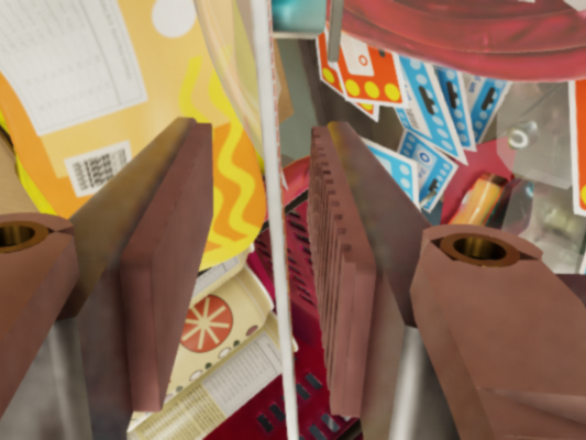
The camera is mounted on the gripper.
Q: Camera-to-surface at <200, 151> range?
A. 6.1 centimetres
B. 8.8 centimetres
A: B
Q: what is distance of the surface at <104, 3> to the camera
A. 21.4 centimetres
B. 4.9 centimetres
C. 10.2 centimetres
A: A
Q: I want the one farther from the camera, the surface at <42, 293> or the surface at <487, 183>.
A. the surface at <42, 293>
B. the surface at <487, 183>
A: B
